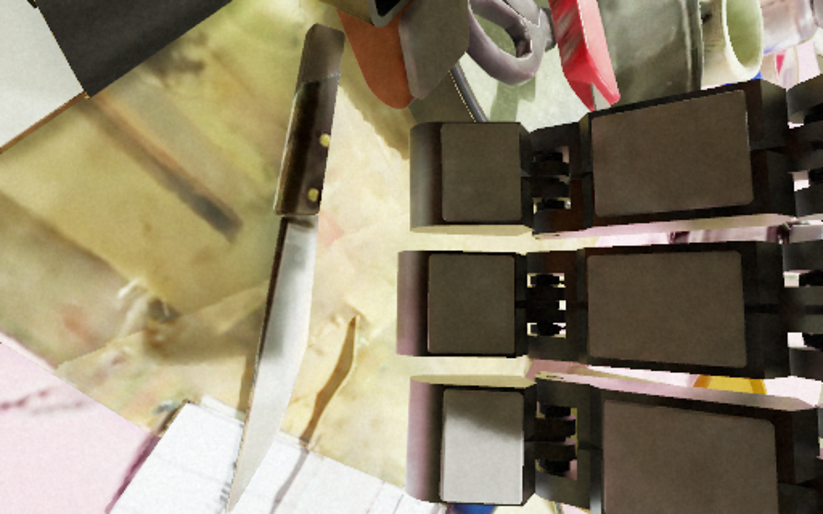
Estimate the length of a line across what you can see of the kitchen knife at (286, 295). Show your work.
Actual size: about 18.6 cm
Edges: (259, 465), (329, 27)
Apparent size = sqrt((329 - 259)^2 + (465 - 27)^2) = 444 px
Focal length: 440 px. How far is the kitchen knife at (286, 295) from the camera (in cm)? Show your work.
Depth = focal length * actual size / apparent size = 440 * 18.6 / 444 = 18.4 cm
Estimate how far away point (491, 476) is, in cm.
10.7
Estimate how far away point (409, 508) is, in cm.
22.3
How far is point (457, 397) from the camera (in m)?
0.109
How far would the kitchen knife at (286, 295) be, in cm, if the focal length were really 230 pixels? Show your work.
Depth = focal length * actual size / apparent size = 230 * 18.6 / 444 = 9.6 cm
